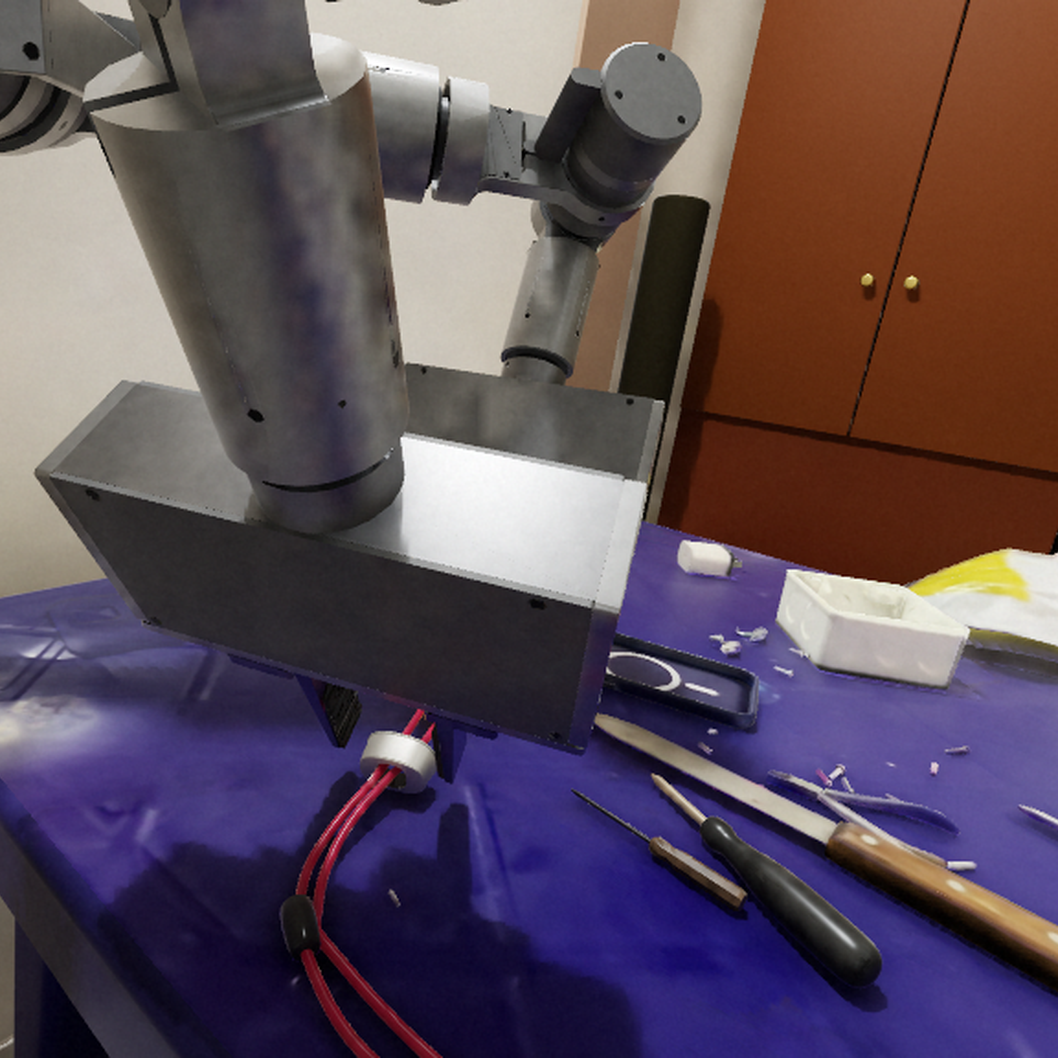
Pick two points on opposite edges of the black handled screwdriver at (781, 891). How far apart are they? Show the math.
Physical size ≈ 12.1 cm
Opposite edges: (658, 775), (875, 980)
Size in the image = sqrt((875 - 658)^2 + (980 - 775)^2) = 299 px
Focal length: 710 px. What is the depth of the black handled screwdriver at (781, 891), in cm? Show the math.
Distance from the camera = focal length * physical size / size in the image = 710 * 12.1 / 299 = 28.7 cm
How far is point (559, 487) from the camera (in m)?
0.186
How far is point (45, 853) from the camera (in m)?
0.268
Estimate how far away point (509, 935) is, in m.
0.259
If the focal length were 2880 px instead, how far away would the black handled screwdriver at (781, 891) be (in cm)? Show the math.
Distance from the camera = focal length * physical size / size in the image = 2880 * 12.1 / 299 = 116.5 cm
